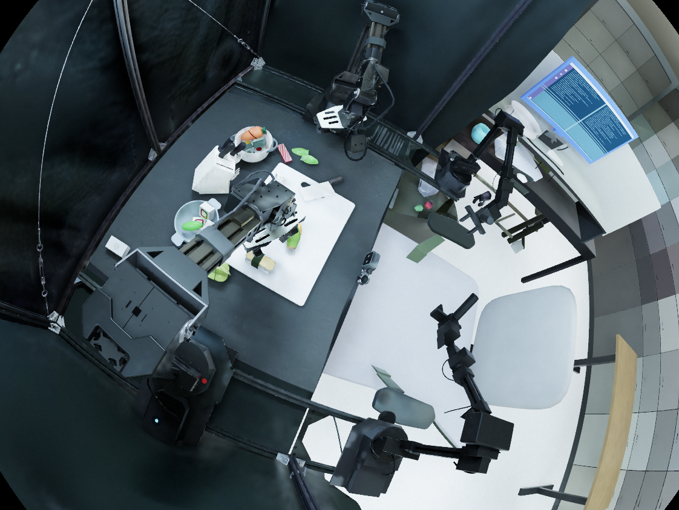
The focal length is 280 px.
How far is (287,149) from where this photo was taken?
86.3 cm

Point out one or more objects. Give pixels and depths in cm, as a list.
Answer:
- toy cleaver (322, 192): 83.6 cm
- white knife block (215, 182): 68.2 cm

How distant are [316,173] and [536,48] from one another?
862mm

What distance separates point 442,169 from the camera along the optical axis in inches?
40.22

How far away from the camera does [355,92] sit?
56.9cm

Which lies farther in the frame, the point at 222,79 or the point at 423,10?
the point at 222,79

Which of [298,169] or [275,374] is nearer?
[275,374]

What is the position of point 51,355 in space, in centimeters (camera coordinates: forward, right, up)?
(32.3, -59.5, -19.9)

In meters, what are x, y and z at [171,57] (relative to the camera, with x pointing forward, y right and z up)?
(0.520, -0.453, 0.531)

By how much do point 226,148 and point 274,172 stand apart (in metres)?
0.213

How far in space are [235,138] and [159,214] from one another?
1.048 feet

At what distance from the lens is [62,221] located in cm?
42.5

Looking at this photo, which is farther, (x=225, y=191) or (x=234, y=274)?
(x=225, y=191)

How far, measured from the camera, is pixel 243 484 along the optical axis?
13.77 inches

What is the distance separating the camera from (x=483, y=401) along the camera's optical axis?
406mm

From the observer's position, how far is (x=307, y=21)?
74.6 centimetres

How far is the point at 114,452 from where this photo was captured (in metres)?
0.284

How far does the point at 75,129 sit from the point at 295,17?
2.635 feet
